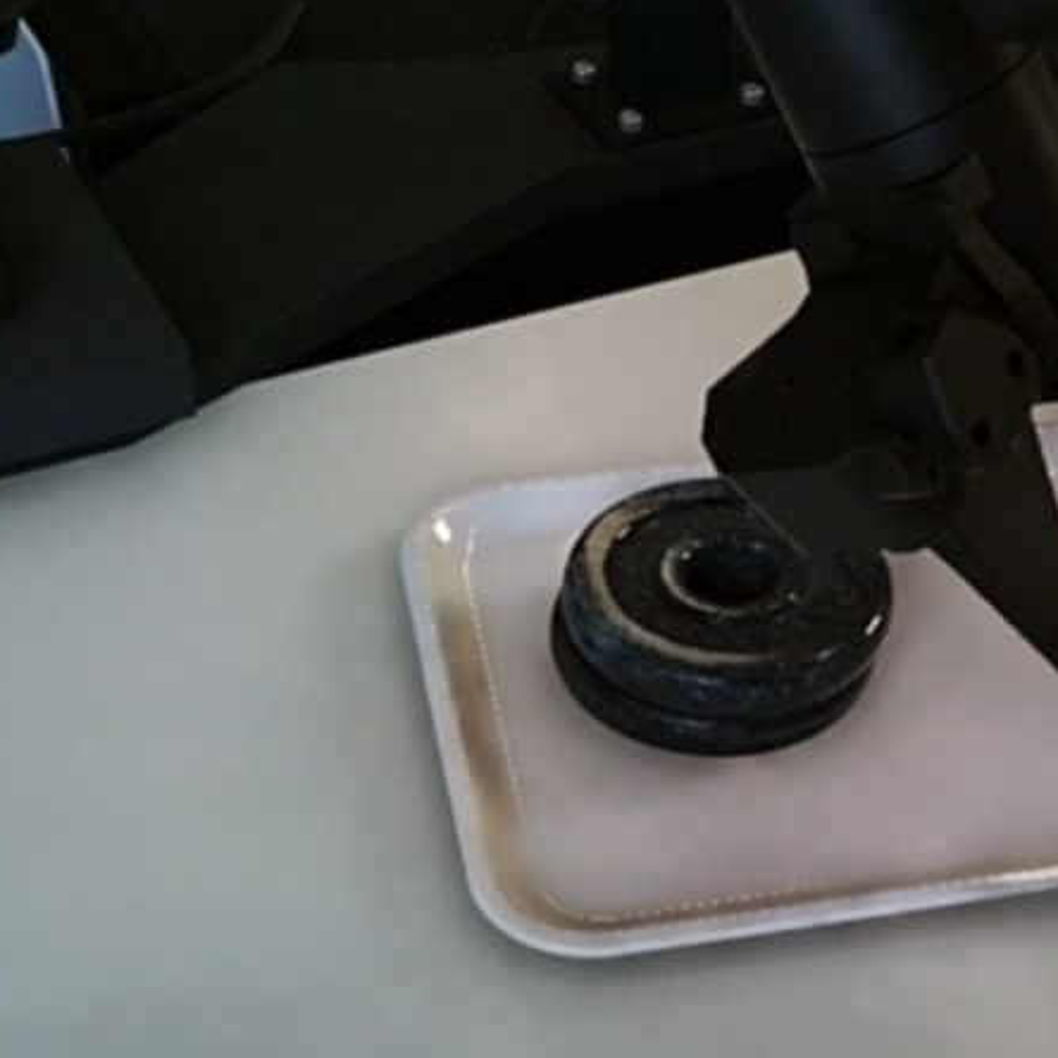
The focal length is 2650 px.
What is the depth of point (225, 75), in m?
1.00
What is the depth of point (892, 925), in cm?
68.9
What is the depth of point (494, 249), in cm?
93.8
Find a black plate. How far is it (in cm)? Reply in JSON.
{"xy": [704, 649], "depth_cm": 71.9}
